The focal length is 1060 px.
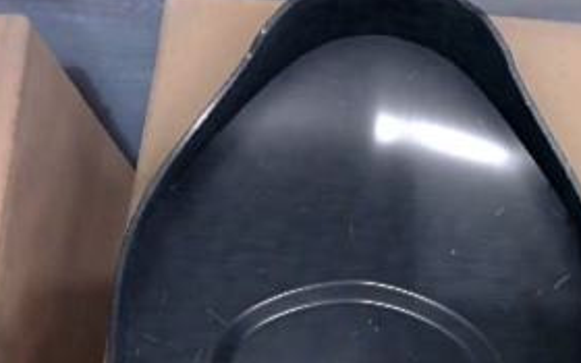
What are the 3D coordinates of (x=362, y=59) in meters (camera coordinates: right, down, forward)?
(0.020, -0.035, 0.304)

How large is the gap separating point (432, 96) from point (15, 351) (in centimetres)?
14.2

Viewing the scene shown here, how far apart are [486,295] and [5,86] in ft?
0.482

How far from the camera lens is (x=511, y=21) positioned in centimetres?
30.8

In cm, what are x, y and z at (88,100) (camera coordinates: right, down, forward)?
(-8.5, -3.4, 44.9)

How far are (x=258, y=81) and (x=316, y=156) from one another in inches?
1.02

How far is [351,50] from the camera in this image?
0.305 m

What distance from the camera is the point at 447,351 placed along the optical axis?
10.87 inches

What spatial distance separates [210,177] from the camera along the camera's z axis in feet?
0.950

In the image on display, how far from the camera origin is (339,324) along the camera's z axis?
28.1cm

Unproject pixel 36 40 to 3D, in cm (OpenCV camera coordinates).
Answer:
(-7.5, -4.2, 31.9)

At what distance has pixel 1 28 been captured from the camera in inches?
12.19

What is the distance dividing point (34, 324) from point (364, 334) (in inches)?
4.31

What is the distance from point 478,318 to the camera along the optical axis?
0.279 metres

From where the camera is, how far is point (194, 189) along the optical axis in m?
0.288

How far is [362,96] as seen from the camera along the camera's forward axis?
30.0cm
